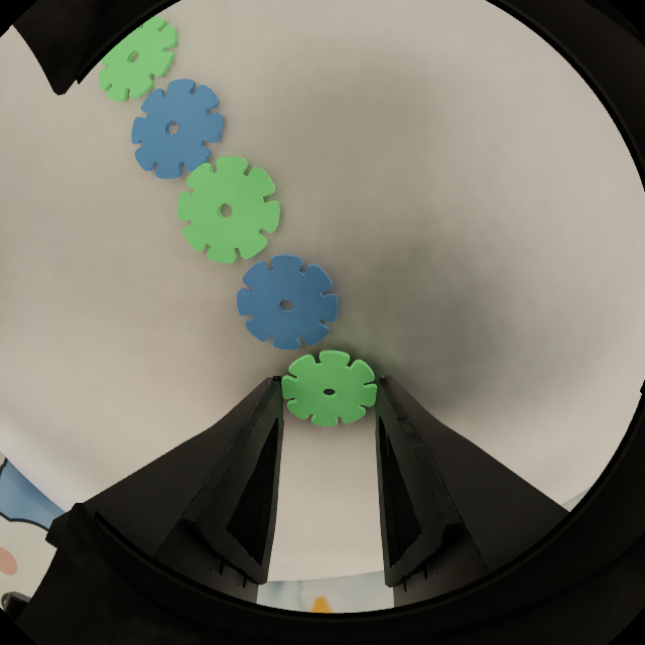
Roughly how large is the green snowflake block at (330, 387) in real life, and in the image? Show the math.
Real span ≈ 3.2 cm
Edges: (283, 396), (373, 379)
Apparent span = sqrt((373 - 283)^2 + (396 - 379)^2) = 92 px
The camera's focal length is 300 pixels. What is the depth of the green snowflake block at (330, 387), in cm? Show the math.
Depth = focal length * real span / apparent span = 300 * 3.2 / 92 = 10.4 cm
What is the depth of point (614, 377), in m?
0.105
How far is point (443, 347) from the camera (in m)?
0.101
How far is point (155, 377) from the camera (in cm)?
11.6
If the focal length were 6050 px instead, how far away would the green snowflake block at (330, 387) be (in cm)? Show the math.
Depth = focal length * real span / apparent span = 6050 * 3.2 / 92 = 210.4 cm
